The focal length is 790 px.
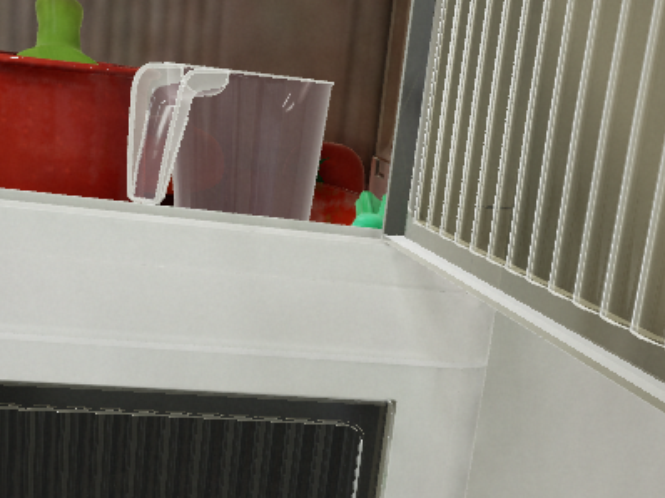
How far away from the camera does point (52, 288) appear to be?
0.284m

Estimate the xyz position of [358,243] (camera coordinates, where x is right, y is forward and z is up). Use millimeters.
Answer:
(10, 291, 2)

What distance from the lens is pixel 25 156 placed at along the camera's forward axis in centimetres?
34.8

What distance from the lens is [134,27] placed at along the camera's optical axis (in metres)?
0.549

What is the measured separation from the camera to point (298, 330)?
295 mm

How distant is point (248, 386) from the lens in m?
0.298

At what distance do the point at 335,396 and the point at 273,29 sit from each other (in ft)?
1.089

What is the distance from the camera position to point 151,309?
289 millimetres

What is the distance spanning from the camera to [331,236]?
0.971 ft

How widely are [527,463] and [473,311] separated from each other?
35.6 cm

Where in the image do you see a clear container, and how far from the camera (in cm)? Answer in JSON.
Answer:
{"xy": [279, 126], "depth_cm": 37.9}

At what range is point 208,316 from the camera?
0.954 feet

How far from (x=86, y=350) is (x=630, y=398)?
0.435 metres

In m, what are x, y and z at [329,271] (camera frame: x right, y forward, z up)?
(0.000, 0.292, -0.009)
